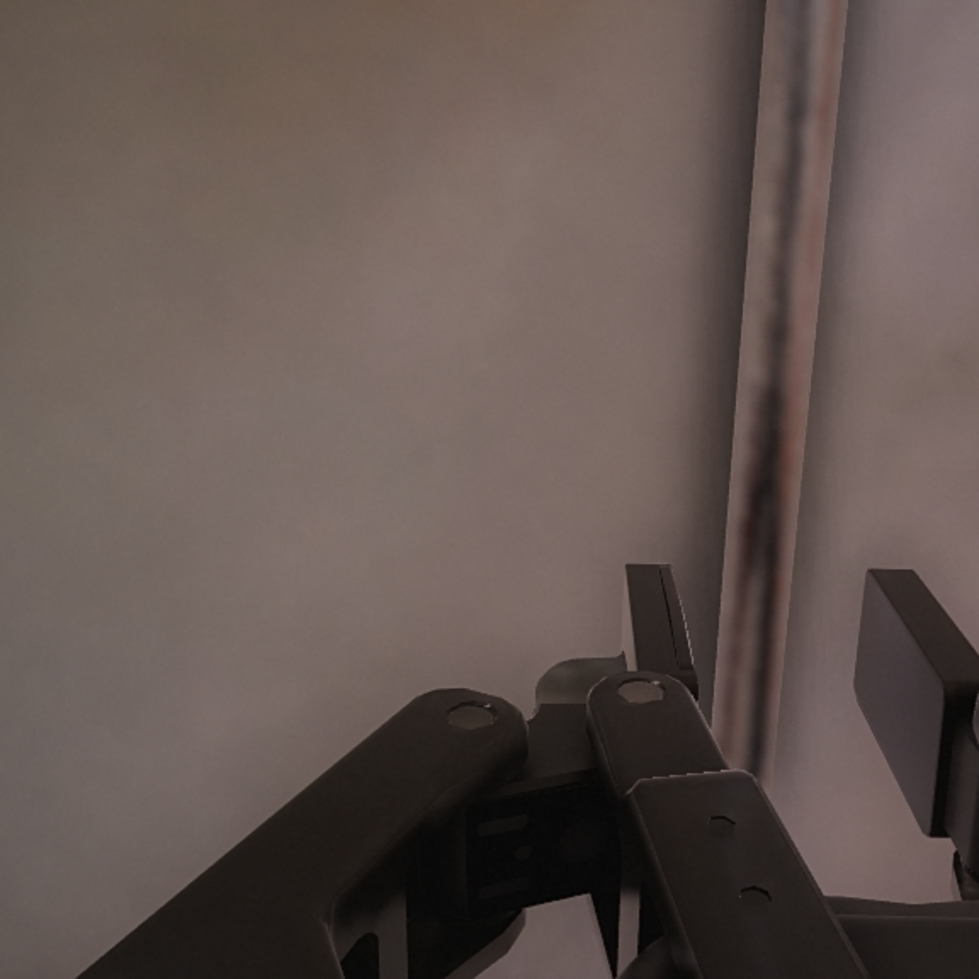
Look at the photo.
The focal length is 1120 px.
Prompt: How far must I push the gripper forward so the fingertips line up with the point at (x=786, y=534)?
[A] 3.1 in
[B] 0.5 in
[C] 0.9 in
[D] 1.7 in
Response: [B]

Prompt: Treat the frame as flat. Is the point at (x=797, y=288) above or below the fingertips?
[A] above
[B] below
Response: [A]

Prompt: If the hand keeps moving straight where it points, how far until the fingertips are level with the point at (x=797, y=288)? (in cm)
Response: 1.3 cm.

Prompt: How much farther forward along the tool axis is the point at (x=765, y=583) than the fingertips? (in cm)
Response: 1.2 cm.

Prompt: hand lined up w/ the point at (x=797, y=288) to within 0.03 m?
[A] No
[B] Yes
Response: [A]

